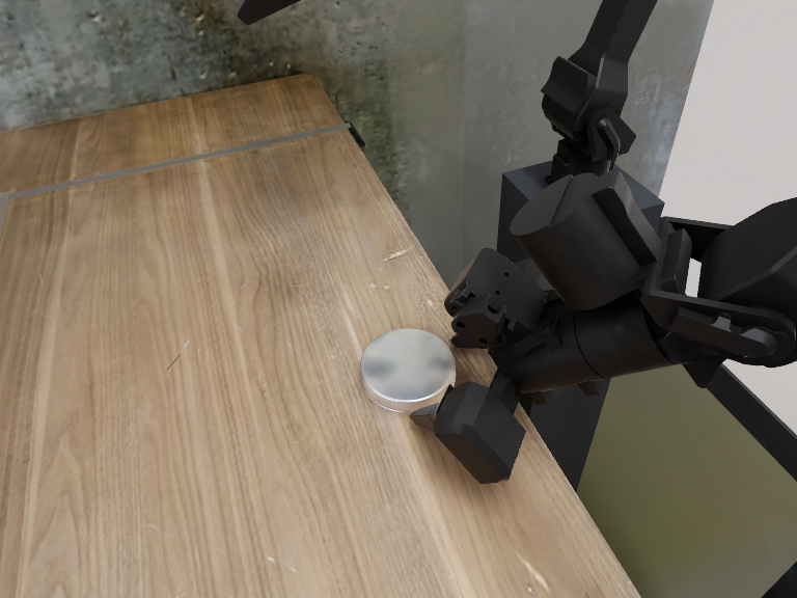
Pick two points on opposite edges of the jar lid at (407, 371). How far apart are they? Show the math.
Actual size ≈ 8.1 cm
Opposite edges: (360, 371), (455, 371)
Size in pixels = 455 − 360 = 95 px
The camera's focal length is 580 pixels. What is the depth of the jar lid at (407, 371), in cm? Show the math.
Depth = focal length × actual size ÷ size in pixels = 580 × 8.1 ÷ 95 = 49.5 cm
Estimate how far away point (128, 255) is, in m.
0.66
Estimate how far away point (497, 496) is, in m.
0.43
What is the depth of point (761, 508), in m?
1.30
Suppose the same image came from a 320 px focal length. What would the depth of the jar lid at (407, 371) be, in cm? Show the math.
Depth = focal length × actual size ÷ size in pixels = 320 × 8.1 ÷ 95 = 27.3 cm
